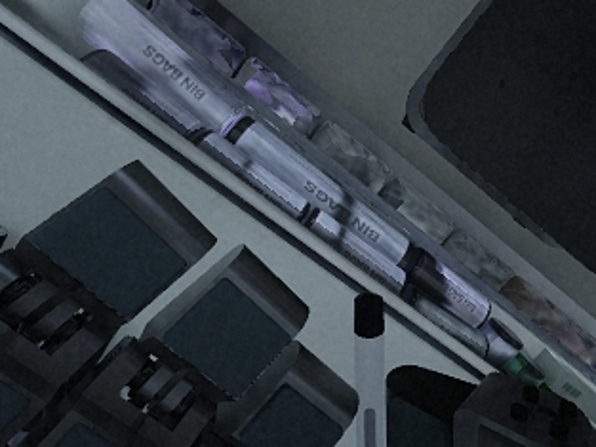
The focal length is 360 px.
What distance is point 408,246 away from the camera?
1.377 feet

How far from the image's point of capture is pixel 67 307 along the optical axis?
0.279ft

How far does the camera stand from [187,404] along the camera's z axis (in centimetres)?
9.4

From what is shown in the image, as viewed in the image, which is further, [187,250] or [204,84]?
[204,84]

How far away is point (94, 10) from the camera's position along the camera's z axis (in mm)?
382

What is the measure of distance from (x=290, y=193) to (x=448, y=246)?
0.603 metres

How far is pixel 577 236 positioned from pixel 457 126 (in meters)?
0.323

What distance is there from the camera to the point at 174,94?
0.393 m

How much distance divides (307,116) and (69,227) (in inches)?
28.29

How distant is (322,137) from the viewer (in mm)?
789

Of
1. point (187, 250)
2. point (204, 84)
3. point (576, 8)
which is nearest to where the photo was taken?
point (187, 250)

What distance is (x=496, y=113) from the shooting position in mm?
573

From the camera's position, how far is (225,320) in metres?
0.084

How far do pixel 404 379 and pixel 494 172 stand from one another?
615 mm

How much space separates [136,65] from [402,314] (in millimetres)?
352

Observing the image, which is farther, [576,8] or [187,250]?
[576,8]

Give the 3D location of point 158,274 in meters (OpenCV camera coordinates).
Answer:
(-0.026, 0.010, 0.080)

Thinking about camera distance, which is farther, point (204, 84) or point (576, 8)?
point (576, 8)

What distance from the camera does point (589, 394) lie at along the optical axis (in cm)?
43.0

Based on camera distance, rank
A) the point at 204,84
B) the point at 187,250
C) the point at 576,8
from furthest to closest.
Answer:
the point at 576,8 > the point at 204,84 > the point at 187,250

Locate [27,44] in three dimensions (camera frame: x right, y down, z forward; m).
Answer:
(-0.124, -0.087, 0.201)

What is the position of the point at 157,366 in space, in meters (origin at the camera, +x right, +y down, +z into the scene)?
(-0.031, 0.034, 0.094)

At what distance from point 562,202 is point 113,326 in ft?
2.445
